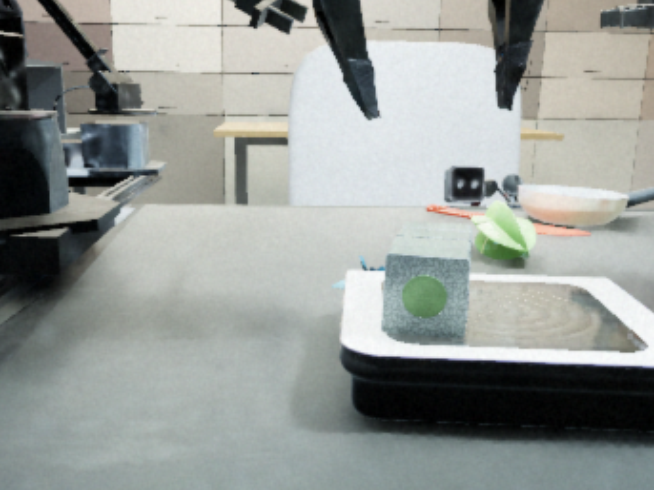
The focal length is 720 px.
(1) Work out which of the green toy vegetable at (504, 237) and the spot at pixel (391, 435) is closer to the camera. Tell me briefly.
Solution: Should be the spot at pixel (391, 435).
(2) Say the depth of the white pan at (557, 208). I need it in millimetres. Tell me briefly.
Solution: The white pan at (557, 208) sits about 773 mm away.
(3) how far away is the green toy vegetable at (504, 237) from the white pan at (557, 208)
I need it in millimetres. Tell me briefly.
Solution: roughly 193 mm
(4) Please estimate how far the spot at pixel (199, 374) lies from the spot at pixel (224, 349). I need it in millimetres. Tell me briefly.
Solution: It's about 37 mm.
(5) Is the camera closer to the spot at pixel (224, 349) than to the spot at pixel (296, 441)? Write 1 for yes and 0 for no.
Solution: 0
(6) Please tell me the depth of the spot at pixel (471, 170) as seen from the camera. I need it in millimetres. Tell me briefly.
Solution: 899 mm or so.
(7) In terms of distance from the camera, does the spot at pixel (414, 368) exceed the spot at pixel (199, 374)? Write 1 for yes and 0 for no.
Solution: 0
